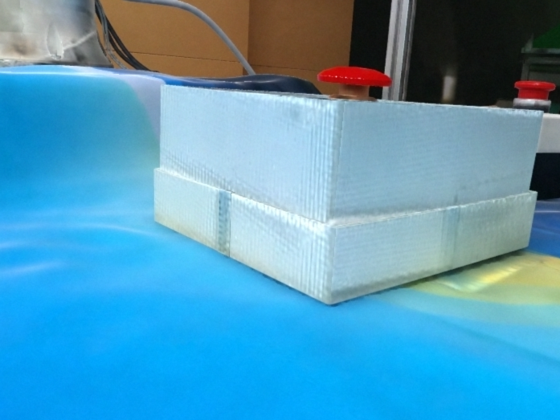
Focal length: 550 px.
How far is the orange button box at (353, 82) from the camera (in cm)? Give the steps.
Physical size ≈ 3.6 cm
Edge pixels: (322, 81), (391, 85)
Size in pixels = √((391 - 322)² + (85 - 81)²) = 69 px
Distance from the camera = focal length · physical size / size in pixels = 550 · 3.6 / 69 = 28.7 cm
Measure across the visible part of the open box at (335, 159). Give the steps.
Physical size ≈ 19.8 cm
Edge pixels: (159, 147), (531, 174)
Size in pixels = √((531 - 159)² + (174 - 147)²) = 373 px
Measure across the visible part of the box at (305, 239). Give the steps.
Physical size ≈ 17.2 cm
Edge pixels: (178, 232), (508, 252)
Size in pixels = √((508 - 178)² + (252 - 232)²) = 331 px
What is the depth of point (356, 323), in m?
0.199
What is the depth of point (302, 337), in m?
0.180
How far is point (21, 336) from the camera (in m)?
0.175
